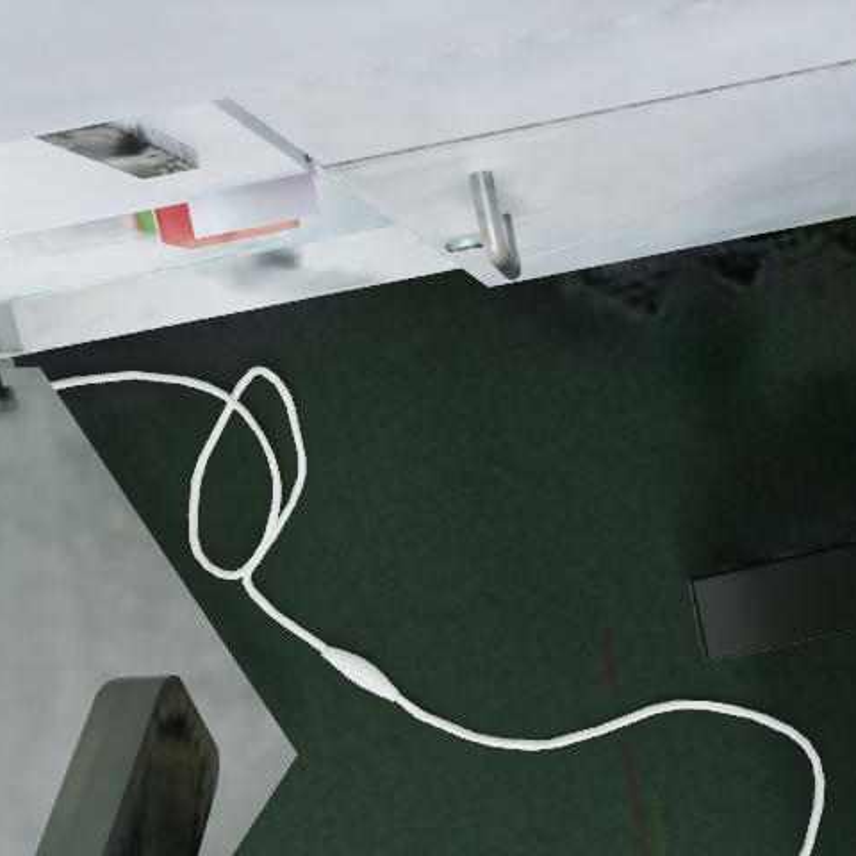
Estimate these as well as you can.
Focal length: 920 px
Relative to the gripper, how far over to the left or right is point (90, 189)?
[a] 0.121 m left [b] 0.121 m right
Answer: a
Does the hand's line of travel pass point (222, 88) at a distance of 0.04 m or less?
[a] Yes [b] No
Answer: b
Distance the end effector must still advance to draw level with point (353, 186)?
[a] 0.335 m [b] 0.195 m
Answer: b
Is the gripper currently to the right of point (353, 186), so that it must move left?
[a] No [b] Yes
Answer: b
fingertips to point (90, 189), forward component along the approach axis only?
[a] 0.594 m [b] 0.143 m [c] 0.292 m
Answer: b
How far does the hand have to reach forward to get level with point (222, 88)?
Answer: 0.030 m.
